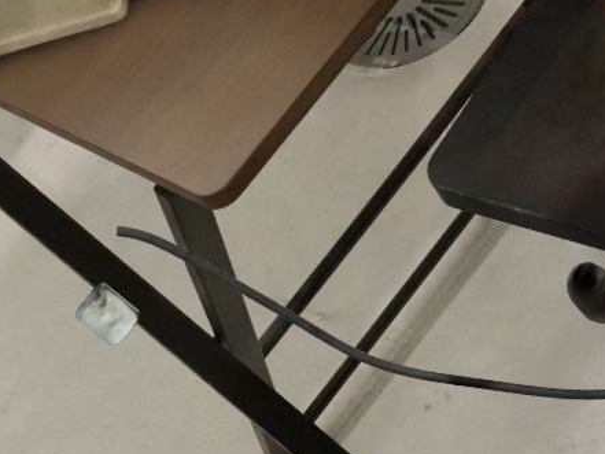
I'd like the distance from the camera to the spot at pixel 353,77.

2.22 meters

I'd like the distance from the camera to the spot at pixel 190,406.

2.02 meters

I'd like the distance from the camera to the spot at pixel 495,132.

1.05 meters

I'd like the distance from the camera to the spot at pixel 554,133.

1.03 meters

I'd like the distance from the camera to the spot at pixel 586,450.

1.76 meters

